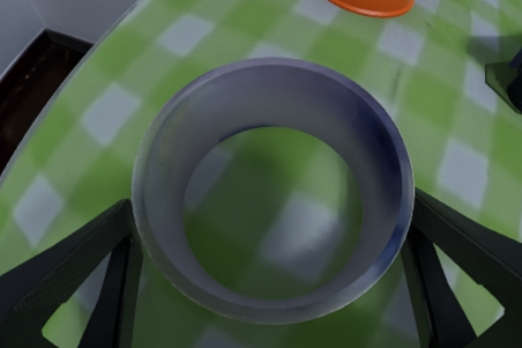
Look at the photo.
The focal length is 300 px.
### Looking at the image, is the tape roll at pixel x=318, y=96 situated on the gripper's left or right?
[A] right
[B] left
[A] right

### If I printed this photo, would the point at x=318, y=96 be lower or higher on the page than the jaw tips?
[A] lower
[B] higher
[B] higher

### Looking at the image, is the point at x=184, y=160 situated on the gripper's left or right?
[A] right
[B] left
[B] left

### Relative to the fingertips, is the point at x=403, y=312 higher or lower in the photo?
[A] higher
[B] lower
[B] lower

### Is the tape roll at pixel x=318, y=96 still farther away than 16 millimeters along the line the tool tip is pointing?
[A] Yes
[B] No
[A] Yes

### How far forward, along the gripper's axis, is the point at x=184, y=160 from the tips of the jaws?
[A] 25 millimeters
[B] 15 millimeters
[A] 25 millimeters

